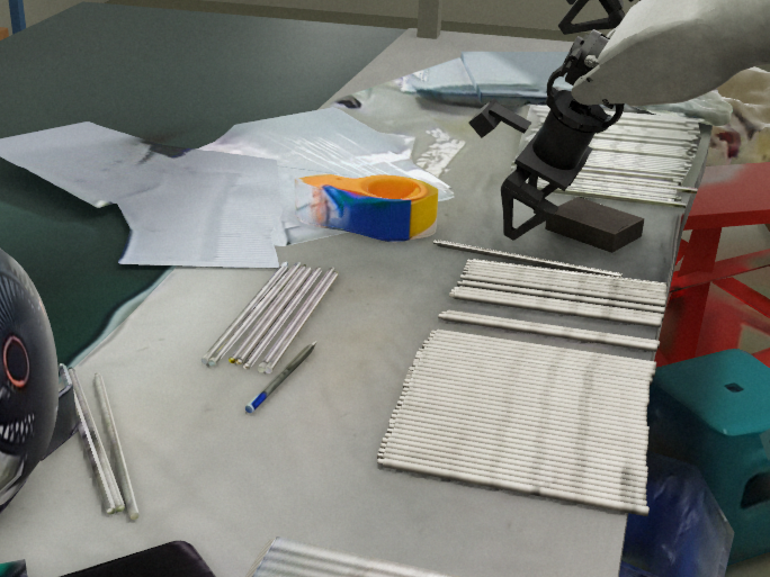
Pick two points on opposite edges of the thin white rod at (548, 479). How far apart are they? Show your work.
Physical size ≈ 22.6 cm
Edge pixels: (379, 449), (646, 497)
Size in the image = √((646 - 379)² + (497 - 449)²) = 271 px
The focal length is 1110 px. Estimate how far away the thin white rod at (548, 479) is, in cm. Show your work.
Depth = focal length × physical size / size in the image = 1110 × 22.6 / 271 = 92.6 cm
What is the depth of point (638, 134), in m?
1.661
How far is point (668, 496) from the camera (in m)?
1.756
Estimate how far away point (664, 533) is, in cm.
177.8
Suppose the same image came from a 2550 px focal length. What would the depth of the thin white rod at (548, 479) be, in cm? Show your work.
Depth = focal length × physical size / size in the image = 2550 × 22.6 / 271 = 212.7 cm
